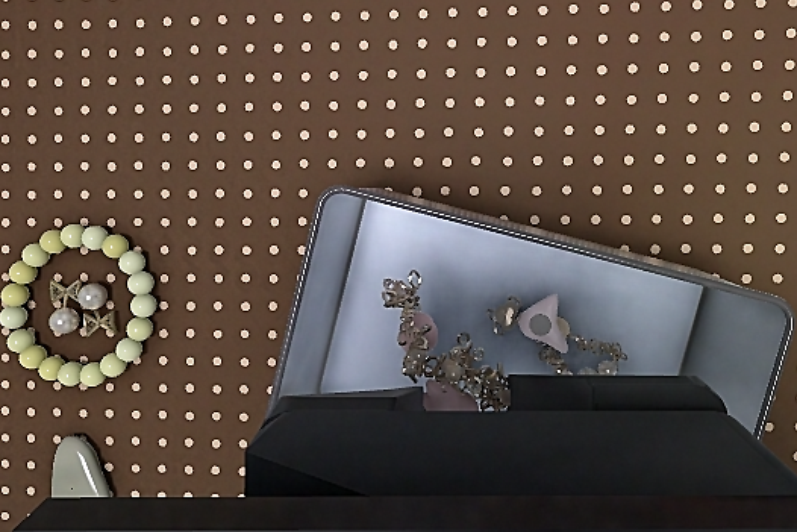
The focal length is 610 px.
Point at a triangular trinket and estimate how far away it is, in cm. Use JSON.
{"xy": [538, 319], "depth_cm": 24.3}
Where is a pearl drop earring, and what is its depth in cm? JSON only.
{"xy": [64, 316], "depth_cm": 26.1}
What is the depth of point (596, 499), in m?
0.066
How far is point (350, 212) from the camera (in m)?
0.241
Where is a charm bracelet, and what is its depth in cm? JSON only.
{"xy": [455, 399], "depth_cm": 16.0}
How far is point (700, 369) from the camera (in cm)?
23.5
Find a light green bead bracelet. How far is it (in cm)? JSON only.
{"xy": [111, 244], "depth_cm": 25.8}
